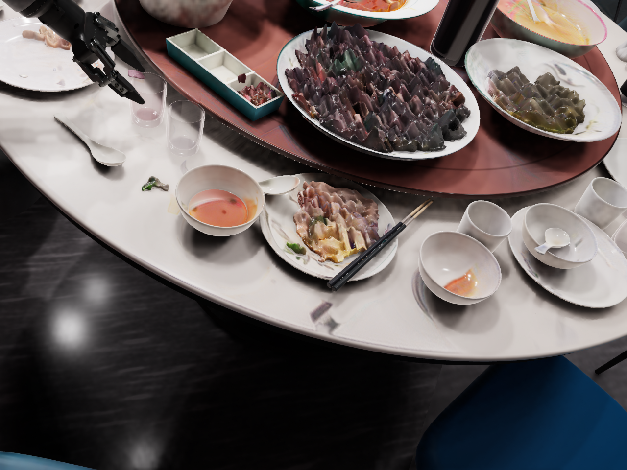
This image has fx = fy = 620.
the white bowl located at (476, 270) width across (inches): 4.7
3D dist the chopstick located at (377, 242) to the white bowl located at (476, 270) (inches): 6.0
depth at the white bowl located at (476, 270) (inches): 35.6
